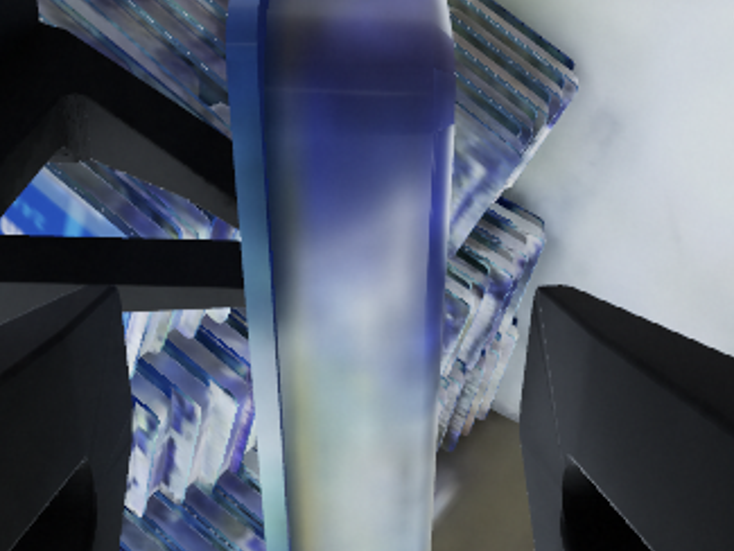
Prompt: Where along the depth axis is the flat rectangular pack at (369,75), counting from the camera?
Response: 2.6 in

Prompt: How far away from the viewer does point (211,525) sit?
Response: 17.4 in

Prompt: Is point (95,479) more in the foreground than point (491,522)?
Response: yes

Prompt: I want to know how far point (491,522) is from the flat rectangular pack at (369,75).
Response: 20.1 in

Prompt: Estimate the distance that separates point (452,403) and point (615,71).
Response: 7.1 in

